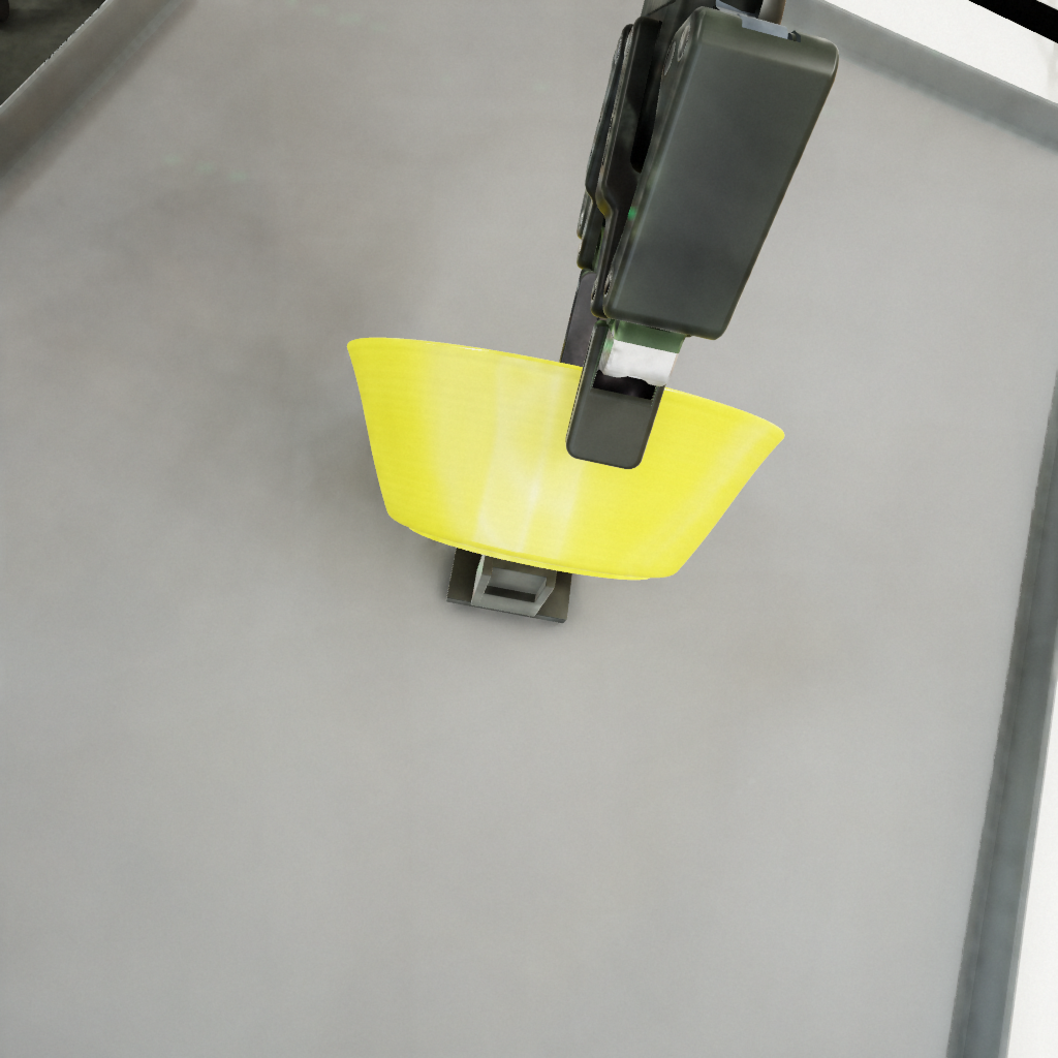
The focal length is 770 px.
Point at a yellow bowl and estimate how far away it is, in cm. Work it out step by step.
Location: (484, 496)
Opposite edges: (366, 428), (732, 501)
Size in the image = sqrt((732 - 366)^2 + (501 - 428)^2) = 373 px
Real size ≈ 13.6 cm
Depth = focal length * real size / size in the image = 770 * 13.6 / 373 = 28.1 cm
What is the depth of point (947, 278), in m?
0.496
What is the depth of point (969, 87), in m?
0.544
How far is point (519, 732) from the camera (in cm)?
35.5
